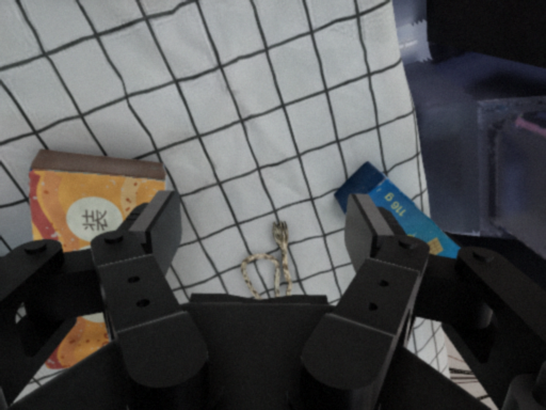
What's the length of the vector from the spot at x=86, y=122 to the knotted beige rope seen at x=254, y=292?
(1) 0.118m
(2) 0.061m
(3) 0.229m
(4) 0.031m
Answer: 3
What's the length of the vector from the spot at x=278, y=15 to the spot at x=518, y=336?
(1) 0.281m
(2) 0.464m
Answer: 1
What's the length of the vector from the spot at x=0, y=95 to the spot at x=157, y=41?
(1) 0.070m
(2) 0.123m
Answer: 2
